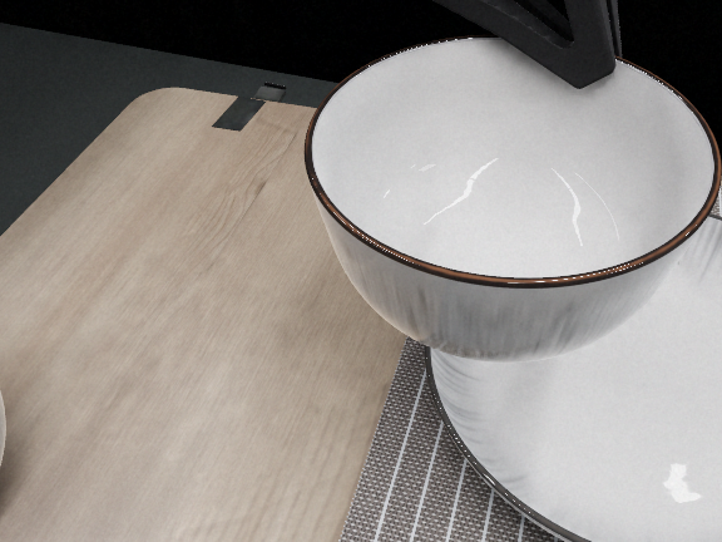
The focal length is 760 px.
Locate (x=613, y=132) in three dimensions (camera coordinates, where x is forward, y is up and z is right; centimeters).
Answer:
(25.3, 4.6, 8.5)

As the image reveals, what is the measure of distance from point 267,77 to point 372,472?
5.312ft

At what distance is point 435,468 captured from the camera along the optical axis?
0.988ft

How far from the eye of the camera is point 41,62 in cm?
191.4

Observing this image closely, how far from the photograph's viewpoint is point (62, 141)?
1.663 m

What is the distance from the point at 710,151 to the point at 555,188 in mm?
67

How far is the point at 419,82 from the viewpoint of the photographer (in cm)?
25.9

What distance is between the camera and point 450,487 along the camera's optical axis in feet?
0.968

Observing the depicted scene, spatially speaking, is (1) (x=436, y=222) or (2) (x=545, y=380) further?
(2) (x=545, y=380)

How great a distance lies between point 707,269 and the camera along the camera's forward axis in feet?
1.155

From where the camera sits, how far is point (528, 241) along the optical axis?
0.859 feet

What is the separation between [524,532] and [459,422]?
0.151 feet

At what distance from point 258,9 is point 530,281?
1.629 metres

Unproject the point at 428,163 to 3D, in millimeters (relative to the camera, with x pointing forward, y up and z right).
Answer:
(275, 39, 24)

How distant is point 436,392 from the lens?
0.287 m

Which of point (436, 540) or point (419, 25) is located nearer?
point (436, 540)

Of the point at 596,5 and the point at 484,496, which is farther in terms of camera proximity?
the point at 484,496
